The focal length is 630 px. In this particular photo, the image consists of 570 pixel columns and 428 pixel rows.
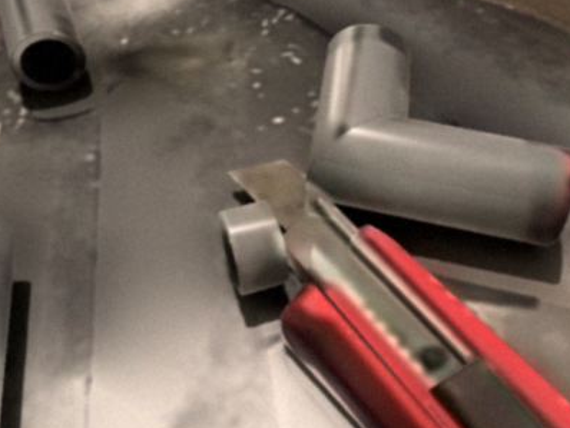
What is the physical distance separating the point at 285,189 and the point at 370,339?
0.050m

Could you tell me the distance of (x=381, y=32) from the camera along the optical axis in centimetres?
18.7

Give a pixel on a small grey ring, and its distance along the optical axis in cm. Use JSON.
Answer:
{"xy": [259, 268], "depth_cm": 14.8}

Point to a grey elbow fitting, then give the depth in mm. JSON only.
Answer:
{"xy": [513, 171], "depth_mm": 153}

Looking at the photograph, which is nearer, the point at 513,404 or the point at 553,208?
the point at 513,404

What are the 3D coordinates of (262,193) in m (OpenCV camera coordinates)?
(-0.006, -0.006, 0.174)

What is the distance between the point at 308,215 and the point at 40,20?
0.104 meters

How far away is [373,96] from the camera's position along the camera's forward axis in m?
0.168

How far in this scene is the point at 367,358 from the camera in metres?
0.139

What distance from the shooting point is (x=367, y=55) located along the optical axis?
0.588ft

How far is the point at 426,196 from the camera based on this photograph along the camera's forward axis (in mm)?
158

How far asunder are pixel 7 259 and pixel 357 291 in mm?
83

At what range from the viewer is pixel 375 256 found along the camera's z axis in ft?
0.512

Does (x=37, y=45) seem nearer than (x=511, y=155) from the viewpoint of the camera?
No

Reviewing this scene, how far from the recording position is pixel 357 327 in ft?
0.488

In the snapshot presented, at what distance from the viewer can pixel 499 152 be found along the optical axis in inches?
6.12

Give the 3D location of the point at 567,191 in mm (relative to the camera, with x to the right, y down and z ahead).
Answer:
(69, -6, 151)

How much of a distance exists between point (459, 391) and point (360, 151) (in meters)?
0.063
